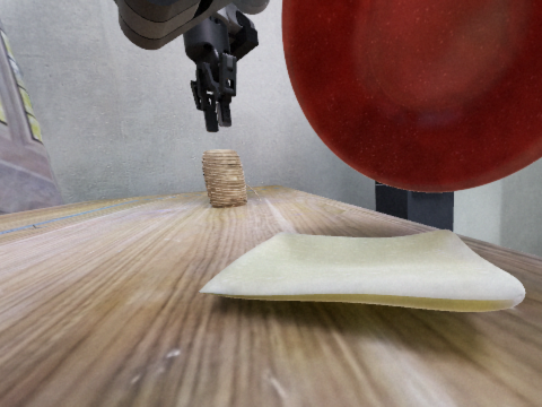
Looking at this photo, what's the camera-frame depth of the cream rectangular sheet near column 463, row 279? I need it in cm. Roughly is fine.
5 cm.

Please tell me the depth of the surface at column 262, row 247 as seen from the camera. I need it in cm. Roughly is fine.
13 cm.

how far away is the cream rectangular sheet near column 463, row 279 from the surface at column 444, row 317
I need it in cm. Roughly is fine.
3 cm.

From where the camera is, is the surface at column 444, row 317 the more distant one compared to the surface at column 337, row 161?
No.

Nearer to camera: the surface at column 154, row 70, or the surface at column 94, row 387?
The surface at column 94, row 387.

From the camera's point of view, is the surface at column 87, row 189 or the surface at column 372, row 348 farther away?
The surface at column 87, row 189.

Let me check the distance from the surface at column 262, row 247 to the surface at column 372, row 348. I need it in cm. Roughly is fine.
8 cm.

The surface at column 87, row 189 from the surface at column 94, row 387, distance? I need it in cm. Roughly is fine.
112 cm.

